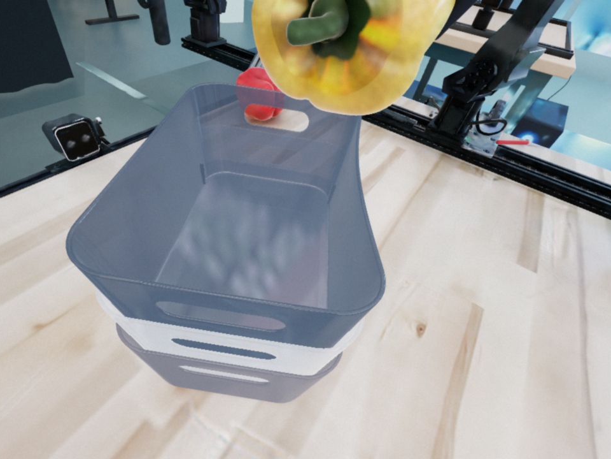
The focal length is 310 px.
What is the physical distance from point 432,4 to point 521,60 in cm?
45.2

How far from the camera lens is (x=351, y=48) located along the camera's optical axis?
11.0 cm

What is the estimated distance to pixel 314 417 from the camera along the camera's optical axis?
0.231 meters

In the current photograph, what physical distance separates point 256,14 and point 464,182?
0.472m

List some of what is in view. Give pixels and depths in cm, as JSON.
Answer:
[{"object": "grey basket", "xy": [279, 387], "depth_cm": 19.0}]

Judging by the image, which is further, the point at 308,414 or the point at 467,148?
the point at 467,148

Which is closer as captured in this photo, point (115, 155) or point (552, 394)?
point (552, 394)

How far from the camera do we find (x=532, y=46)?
1.496 feet

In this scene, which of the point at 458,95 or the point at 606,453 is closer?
the point at 606,453

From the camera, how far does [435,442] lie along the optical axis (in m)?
0.236

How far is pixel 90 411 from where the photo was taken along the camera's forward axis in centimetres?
20.4

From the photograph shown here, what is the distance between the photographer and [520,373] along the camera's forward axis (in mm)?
289

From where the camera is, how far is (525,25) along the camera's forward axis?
430 millimetres

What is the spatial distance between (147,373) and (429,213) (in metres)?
0.379

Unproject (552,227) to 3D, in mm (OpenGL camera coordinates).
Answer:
(340, 2, -455)

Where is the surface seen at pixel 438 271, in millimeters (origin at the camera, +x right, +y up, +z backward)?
(148, -47, -359)

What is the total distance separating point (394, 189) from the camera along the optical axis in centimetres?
45.8

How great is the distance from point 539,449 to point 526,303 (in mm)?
146
